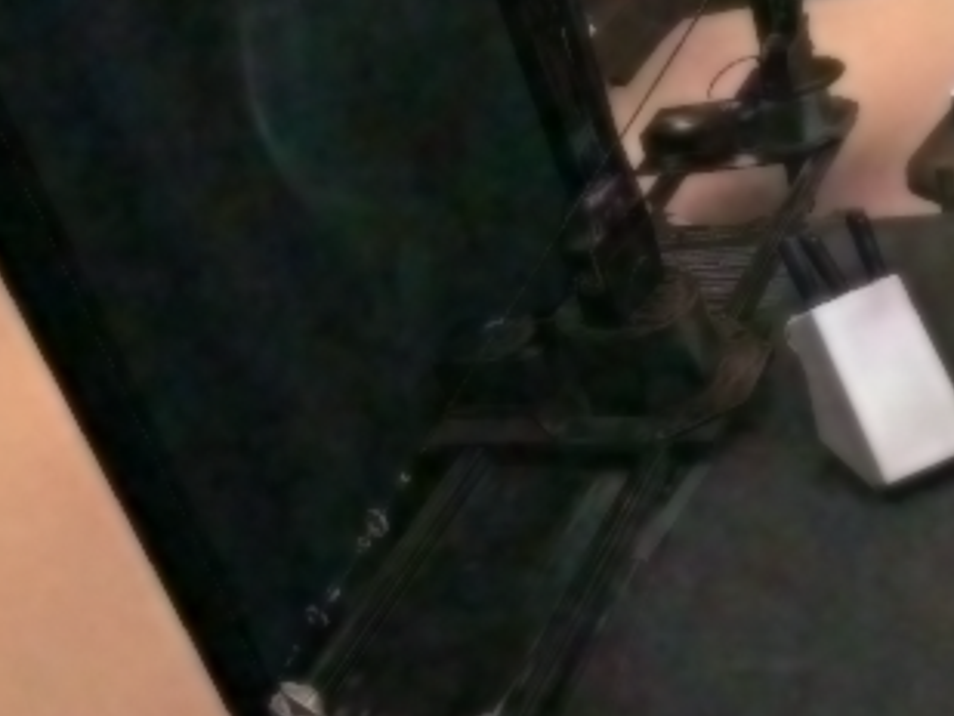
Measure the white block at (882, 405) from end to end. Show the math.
Actual size: about 13.7 cm
Opposite edges: (831, 299), (916, 474)
Size in pixels = sqrt((916 - 831)^2 + (474 - 299)^2) = 195 px
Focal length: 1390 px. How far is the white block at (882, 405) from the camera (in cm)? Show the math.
Distance = focal length * actual size / size in pixels = 1390 * 13.7 / 195 = 97.7 cm
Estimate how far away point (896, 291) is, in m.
1.00
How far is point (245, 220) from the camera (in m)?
0.97
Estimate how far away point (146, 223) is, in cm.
89.0
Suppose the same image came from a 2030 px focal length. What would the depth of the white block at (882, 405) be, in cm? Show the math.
Distance = focal length * actual size / size in pixels = 2030 * 13.7 / 195 = 142.6 cm
